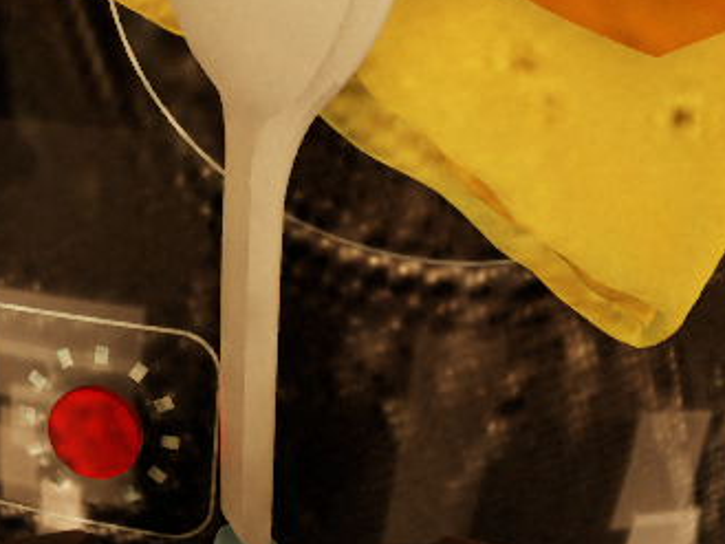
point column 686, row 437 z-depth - 8 centimeters.
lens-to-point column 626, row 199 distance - 7 centimeters.
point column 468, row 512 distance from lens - 8 centimeters.
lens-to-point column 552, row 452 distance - 8 centimeters.
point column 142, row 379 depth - 8 centimeters.
